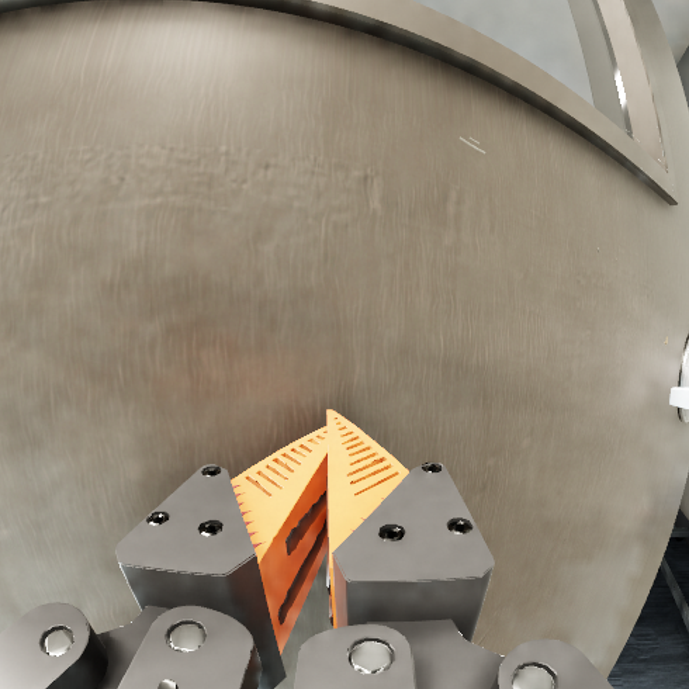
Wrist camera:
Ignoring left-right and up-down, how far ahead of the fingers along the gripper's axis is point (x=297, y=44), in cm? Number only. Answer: 1.9
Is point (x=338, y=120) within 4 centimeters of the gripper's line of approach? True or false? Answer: False
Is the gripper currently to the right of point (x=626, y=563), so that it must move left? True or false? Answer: False
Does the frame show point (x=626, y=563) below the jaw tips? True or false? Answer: True
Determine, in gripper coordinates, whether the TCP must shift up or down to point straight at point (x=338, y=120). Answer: up
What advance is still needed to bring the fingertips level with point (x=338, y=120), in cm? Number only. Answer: 2.3
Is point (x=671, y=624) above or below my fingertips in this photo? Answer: Below
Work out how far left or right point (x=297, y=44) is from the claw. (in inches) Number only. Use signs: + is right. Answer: -0.4
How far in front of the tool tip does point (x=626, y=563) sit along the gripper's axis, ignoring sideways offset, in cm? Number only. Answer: 11.4
